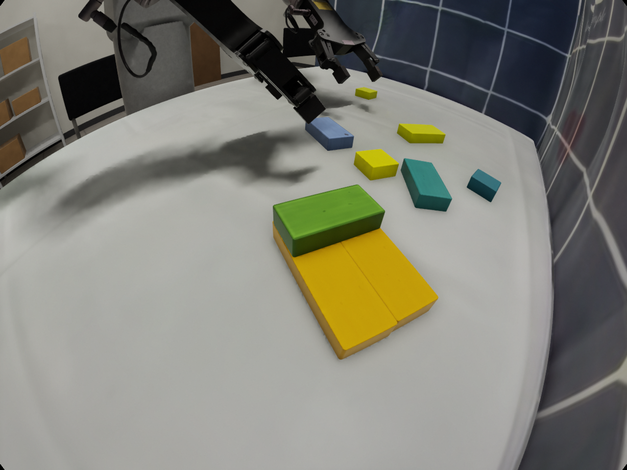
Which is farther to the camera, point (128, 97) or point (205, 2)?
point (128, 97)

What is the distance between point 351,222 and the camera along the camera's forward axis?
14.6 cm

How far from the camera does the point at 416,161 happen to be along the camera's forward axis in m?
0.236

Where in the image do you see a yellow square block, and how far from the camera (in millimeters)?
(373, 168), 221 millimeters

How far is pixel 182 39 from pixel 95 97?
32.33 inches

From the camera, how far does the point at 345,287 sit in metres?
0.132

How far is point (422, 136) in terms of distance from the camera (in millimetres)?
299

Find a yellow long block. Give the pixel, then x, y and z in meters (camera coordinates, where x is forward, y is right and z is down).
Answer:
(437, 137), at (0.306, 0.161, -0.127)

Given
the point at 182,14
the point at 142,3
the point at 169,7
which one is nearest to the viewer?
the point at 142,3

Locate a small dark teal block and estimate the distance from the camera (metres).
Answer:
(483, 186), 0.225 metres

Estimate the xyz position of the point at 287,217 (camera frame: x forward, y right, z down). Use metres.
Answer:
(0.145, -0.014, -0.009)

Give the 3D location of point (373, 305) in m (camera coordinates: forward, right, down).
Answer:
(0.125, 0.029, 0.034)

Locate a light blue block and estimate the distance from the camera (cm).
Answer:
(329, 131), 26.8 cm

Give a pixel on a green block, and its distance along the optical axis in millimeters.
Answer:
[312, 220], 145 millimeters

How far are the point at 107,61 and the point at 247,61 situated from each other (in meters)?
1.209

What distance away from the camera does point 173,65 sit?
15.68 inches

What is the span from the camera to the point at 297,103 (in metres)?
0.161

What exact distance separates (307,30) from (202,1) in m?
1.895

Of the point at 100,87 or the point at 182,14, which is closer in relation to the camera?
the point at 182,14

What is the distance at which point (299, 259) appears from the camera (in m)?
0.143

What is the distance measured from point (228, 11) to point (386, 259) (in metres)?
0.188

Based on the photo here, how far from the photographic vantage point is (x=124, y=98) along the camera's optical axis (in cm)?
41.1

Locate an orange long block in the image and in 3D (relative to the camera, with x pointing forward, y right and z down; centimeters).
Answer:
[343,311], at (12.2, 1.4, 3.6)
